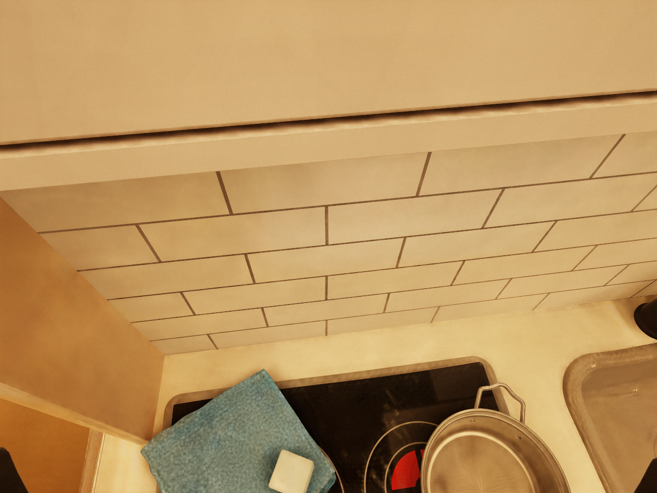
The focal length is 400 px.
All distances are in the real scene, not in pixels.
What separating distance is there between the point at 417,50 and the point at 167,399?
0.34 meters

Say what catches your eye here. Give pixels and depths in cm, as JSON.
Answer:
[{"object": "white cube", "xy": [294, 474], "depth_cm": 26.9}]

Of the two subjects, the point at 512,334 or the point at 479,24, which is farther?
the point at 512,334

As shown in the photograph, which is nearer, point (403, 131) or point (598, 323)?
point (403, 131)

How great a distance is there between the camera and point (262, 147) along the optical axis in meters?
0.08

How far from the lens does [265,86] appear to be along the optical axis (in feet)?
0.23

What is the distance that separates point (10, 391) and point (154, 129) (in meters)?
0.18

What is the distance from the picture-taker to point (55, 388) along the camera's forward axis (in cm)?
20.6

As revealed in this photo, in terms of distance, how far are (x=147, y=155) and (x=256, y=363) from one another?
29.5 cm

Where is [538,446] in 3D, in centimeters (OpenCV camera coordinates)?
(15.0, 14.3, 28.3)

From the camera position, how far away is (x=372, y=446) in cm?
30.7

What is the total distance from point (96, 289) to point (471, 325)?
0.31m

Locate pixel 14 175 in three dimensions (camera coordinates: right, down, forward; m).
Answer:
(-0.063, -0.014, 0.080)

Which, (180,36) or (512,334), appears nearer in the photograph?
(180,36)

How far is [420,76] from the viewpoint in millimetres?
73

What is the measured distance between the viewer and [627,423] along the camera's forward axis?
0.38 meters

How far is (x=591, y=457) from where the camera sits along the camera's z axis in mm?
305

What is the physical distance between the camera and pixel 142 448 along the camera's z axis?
31.0 centimetres
